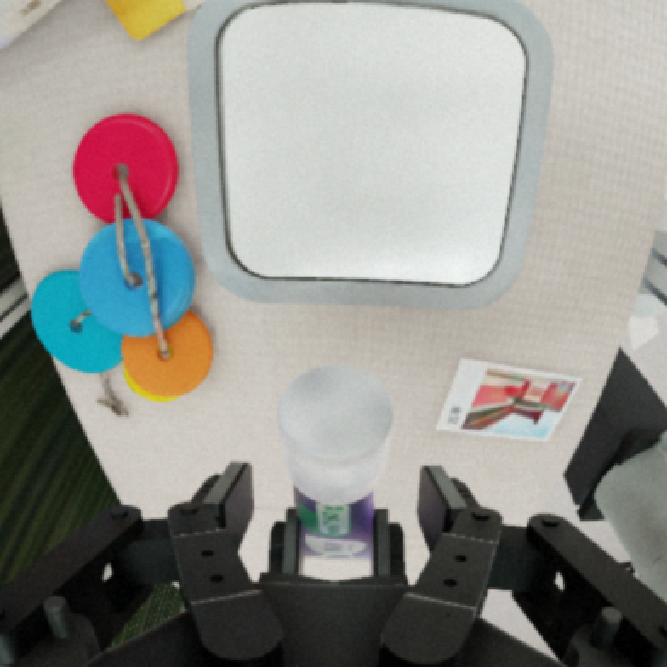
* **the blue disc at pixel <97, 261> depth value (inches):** 12.7
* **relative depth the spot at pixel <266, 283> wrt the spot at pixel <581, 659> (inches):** 5.3
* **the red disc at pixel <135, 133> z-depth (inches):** 11.4
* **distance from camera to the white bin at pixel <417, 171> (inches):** 6.4
